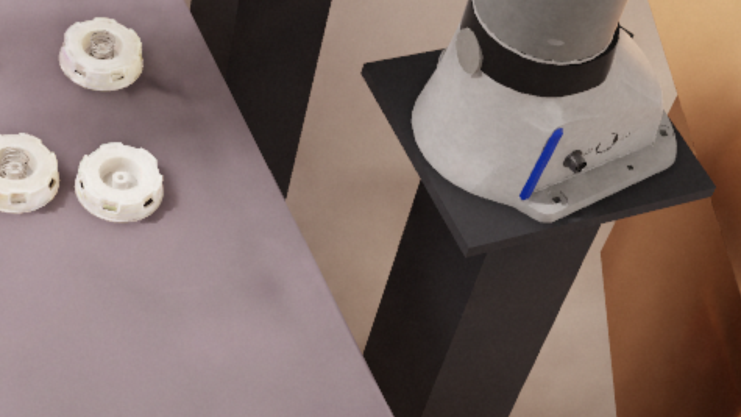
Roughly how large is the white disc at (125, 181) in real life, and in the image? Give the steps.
True size ≈ 6.4 cm
Opposite edges: (74, 181), (161, 181)
Size in the image = 161 − 74 = 87 px
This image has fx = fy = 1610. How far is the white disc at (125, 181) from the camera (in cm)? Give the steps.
Depth = focal length × true size / size in the image = 1610 × 6.4 / 87 = 118.4 cm
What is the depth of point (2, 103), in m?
1.240
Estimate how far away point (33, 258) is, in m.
1.163
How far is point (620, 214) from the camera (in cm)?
129.6
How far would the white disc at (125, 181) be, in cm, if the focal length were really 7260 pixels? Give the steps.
Depth = focal length × true size / size in the image = 7260 × 6.4 / 87 = 534.1 cm
